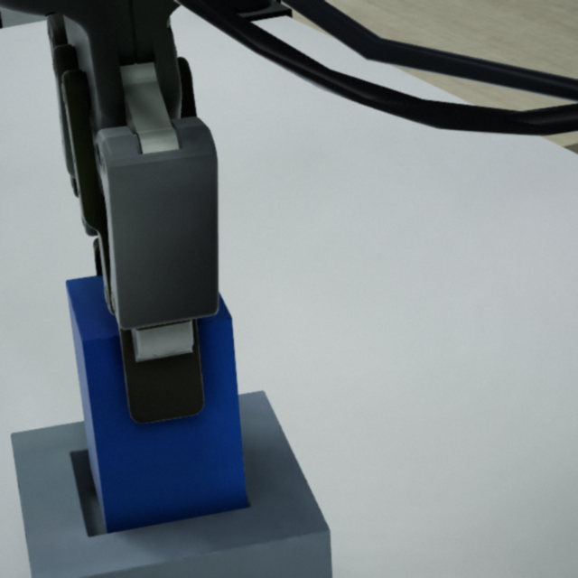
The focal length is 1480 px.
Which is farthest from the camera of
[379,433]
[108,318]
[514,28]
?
[514,28]

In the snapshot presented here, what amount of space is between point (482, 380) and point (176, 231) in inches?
13.32

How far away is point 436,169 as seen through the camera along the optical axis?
92.5cm

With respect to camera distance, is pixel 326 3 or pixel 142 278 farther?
pixel 142 278

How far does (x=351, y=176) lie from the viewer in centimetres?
92.2

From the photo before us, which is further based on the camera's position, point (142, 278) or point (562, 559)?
point (562, 559)

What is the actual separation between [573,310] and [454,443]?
0.460 ft

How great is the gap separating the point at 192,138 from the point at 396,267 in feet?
1.465

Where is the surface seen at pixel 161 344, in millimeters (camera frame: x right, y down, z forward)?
(-36, 15, 411)

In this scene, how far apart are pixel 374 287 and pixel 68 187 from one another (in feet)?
0.812

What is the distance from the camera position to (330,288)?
0.780 m

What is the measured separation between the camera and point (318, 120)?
101.8 cm

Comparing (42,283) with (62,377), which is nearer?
(62,377)

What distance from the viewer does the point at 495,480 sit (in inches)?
24.02

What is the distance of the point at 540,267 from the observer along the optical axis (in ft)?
2.590

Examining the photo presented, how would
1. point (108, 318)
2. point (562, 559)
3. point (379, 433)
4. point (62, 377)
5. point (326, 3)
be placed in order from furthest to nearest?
point (62, 377) → point (379, 433) → point (562, 559) → point (108, 318) → point (326, 3)

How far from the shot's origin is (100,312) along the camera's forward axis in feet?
1.448

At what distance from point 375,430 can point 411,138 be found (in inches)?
14.44

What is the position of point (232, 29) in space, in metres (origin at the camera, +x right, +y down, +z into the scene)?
(-0.011, -0.053, 0.299)

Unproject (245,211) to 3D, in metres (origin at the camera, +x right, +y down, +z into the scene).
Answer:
(-0.026, -0.046, 0.880)

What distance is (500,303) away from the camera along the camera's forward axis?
2.473ft

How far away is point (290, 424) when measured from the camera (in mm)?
659

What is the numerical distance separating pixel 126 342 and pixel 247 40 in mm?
145
